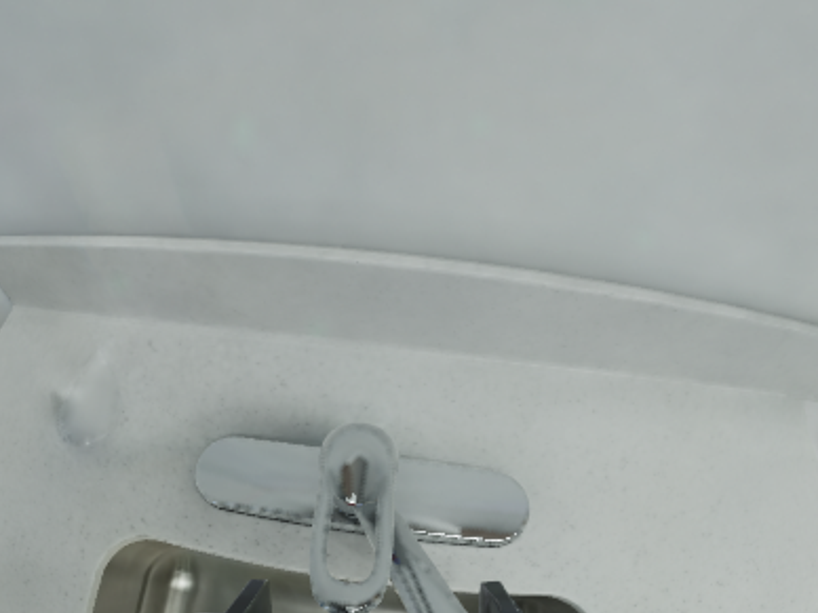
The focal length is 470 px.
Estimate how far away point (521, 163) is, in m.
0.269
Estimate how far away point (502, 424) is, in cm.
37.8
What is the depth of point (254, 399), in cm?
38.5
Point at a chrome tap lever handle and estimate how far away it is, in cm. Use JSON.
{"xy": [367, 475], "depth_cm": 24.6}
